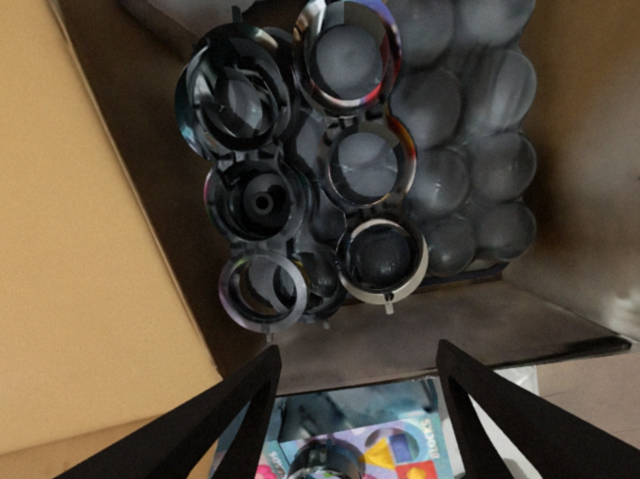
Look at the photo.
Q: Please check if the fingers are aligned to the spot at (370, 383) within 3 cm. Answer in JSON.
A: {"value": false}
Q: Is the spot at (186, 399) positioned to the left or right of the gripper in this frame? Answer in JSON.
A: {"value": "left"}
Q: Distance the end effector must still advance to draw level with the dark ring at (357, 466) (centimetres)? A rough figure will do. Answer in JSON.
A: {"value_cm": 2}
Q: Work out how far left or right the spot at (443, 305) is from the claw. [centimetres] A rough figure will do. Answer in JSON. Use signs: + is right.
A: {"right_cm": 9}
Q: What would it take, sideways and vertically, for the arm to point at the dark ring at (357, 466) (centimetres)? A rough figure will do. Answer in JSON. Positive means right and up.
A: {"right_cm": 0, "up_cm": -14}
